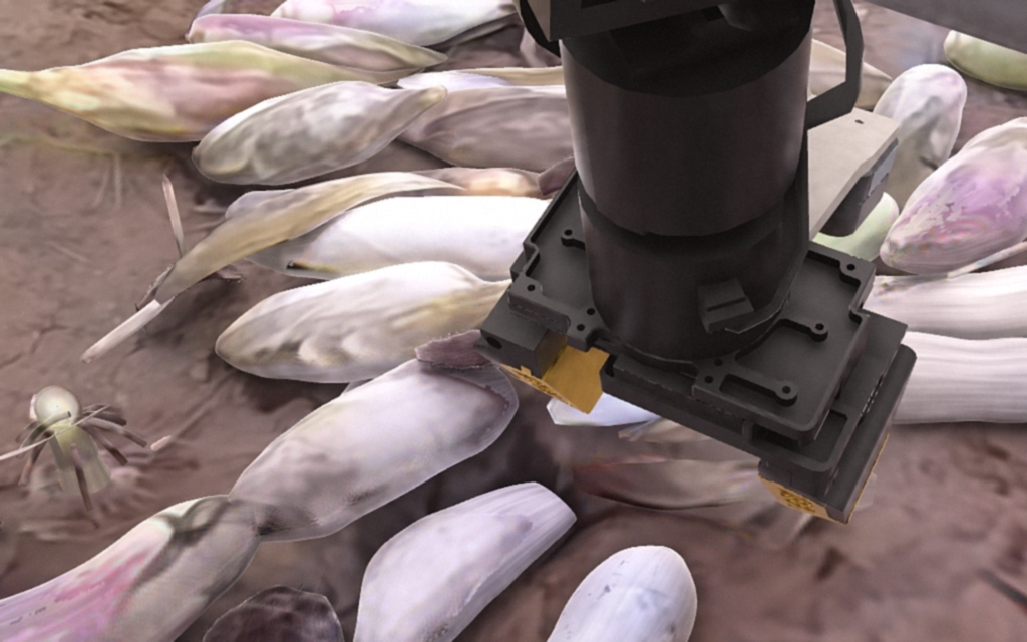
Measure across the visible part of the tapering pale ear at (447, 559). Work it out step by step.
Actual span ≈ 5.1 cm
Opposite edges: (413, 523), (488, 602)
Apparent span = √((488 − 413)² + (602 − 523)²) = 109 px
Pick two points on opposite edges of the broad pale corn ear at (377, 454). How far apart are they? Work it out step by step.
Actual span ≈ 5.5 cm
Opposite edges: (342, 395), (401, 495)
Apparent span = √((401 − 342)² + (495 − 395)²) = 116 px
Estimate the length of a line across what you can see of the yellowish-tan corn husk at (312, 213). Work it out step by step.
Actual span ≈ 15.4 cm
Opposite edges: (171, 268), (416, 173)
Apparent span = √((416 − 171)² + (268 − 173)²) = 263 px
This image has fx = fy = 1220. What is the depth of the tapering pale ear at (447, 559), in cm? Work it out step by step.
Depth = focal length × actual span ÷ apparent span = 1220 × 5.1 ÷ 109 = 57.1 cm
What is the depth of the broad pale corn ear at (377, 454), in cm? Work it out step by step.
Depth = focal length × actual span ÷ apparent span = 1220 × 5.5 ÷ 116 = 57.8 cm
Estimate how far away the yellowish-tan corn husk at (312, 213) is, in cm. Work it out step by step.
Depth = focal length × actual span ÷ apparent span = 1220 × 15.4 ÷ 263 = 71.4 cm
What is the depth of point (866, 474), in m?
0.377
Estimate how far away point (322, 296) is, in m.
0.669
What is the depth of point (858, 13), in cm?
101.5
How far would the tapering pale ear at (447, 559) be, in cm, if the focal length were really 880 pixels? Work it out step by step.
Depth = focal length × actual span ÷ apparent span = 880 × 5.1 ÷ 109 = 41.2 cm
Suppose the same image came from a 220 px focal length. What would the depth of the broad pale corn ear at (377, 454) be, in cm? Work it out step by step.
Depth = focal length × actual span ÷ apparent span = 220 × 5.5 ÷ 116 = 10.4 cm
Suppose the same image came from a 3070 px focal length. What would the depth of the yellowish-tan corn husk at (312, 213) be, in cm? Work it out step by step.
Depth = focal length × actual span ÷ apparent span = 3070 × 15.4 ÷ 263 = 179.8 cm
